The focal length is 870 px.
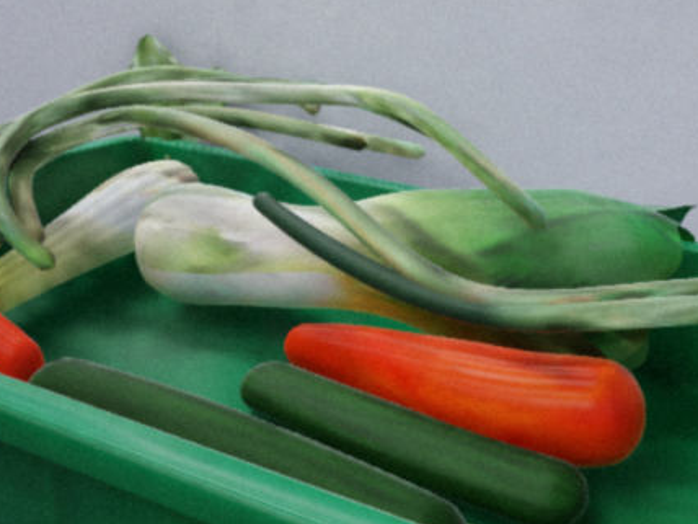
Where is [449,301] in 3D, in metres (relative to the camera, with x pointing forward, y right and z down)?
(0.266, 0.031, 0.012)

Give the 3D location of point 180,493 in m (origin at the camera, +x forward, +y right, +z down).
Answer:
(0.183, -0.035, 0.048)

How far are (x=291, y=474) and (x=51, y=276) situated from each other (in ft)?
0.64

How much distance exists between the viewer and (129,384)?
27.6 cm

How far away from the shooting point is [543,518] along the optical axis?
0.815 ft

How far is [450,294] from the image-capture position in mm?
266

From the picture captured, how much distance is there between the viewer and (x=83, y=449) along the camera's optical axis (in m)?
0.20

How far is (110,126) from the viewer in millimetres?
373

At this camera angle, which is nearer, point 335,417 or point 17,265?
point 335,417

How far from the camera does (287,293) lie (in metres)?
0.35

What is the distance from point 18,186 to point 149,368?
87mm

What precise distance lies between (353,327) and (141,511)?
0.430 ft

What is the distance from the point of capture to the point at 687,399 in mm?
346

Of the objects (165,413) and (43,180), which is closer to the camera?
(165,413)

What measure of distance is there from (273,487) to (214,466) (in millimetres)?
15

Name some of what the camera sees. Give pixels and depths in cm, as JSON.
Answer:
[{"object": "courgette", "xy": [548, 501], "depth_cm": 24.8}, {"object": "red-orange carrot", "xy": [599, 399], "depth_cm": 25.8}]

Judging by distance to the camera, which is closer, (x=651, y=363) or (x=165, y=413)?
(x=165, y=413)

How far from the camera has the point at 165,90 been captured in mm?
380
